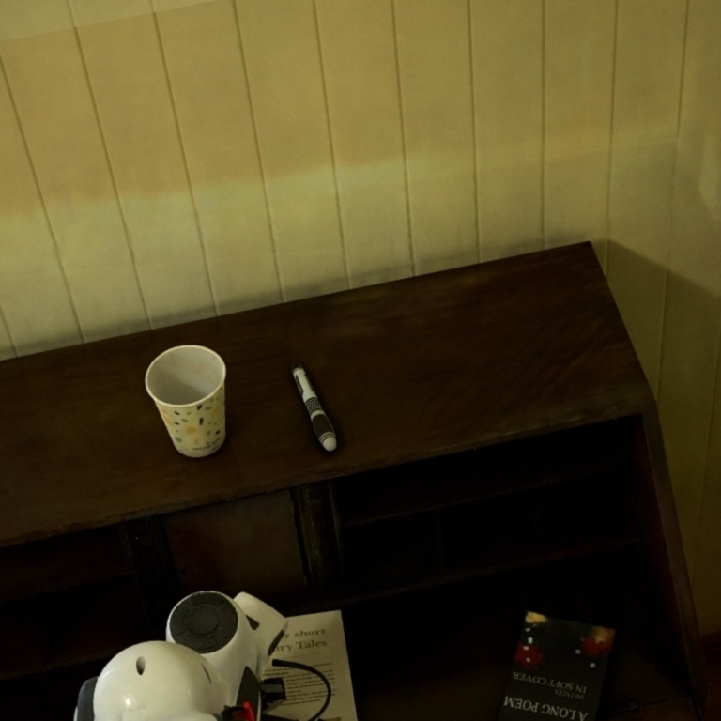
please estimate depth for the white patterned paper cup at (202, 409)
(in m) 1.94
Where along the depth axis is the point at (106, 214), counting from the camera? (in m) 2.03
Not the pixel distance, the real one: how far is the point at (387, 345) from the white patterned paper cup at (202, 409)? (in m) 0.27
How much distance separates the camera from the point at (240, 713)? (in m) 1.44
Has the point at (624, 110) got more than 1 metre of space between it and the camera? (Y/N) Y
